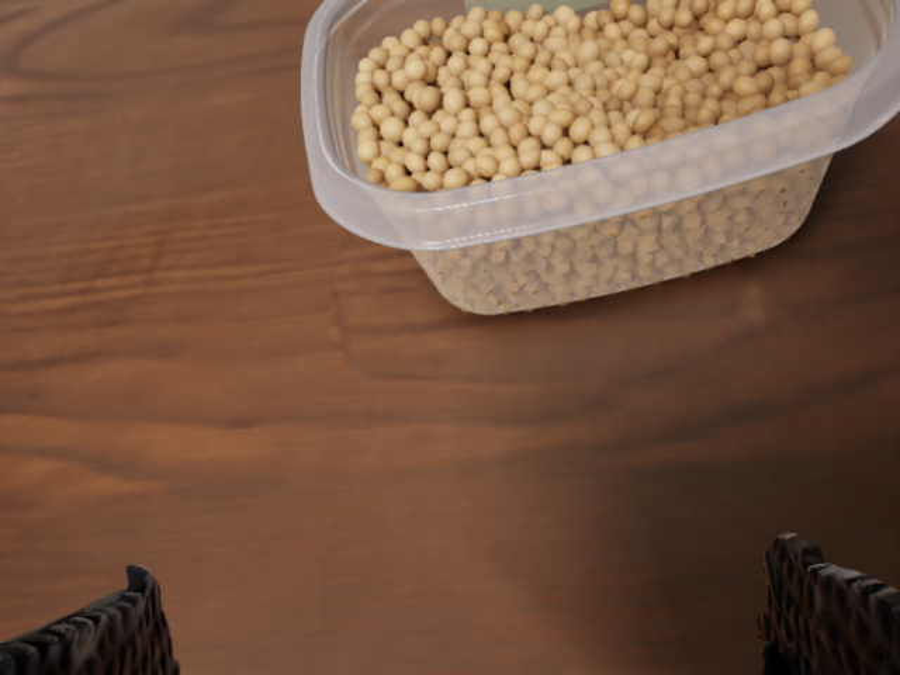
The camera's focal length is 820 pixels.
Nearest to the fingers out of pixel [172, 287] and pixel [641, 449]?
Pixel [641, 449]
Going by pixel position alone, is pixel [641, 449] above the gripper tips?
Yes
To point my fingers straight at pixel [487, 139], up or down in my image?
Up
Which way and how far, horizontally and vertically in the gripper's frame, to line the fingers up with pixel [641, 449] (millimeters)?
Right 52 mm; down 37 mm
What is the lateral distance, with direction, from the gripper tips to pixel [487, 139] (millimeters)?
Right 9 mm
